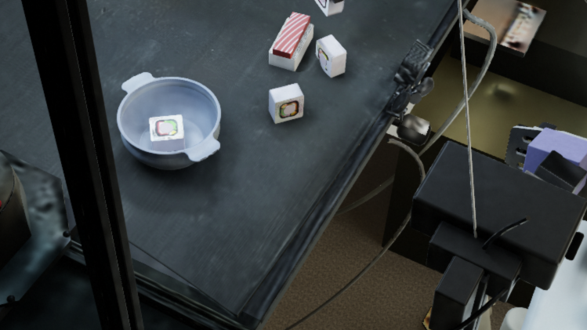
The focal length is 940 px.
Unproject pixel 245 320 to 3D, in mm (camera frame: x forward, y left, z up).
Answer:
(982, 50, -162)

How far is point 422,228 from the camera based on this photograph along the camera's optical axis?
618mm

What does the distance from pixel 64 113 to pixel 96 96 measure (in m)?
0.020

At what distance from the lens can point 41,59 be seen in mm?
431

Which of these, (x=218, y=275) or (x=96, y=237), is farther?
(x=218, y=275)

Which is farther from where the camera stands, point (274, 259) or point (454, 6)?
point (454, 6)

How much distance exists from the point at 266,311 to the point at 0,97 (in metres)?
0.445

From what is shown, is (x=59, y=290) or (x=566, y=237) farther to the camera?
(x=59, y=290)

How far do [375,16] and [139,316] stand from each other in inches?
29.59

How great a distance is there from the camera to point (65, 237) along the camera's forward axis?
1000mm

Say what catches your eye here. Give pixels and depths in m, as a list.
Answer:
- flat carton (508, 16): 1.644 m
- white rectangular block (307, 38): 1.223 m
- pot (208, 111): 1.135 m
- white sushi slice (330, 52): 1.178 m

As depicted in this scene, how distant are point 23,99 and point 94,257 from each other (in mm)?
652

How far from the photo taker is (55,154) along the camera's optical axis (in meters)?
1.111

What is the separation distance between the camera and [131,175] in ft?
3.593

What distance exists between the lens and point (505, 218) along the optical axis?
584mm

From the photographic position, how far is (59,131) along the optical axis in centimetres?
47.0

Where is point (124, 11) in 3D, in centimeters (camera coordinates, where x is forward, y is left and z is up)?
(127.1, 22.9, 20.7)

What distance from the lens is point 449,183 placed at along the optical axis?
60.0 cm
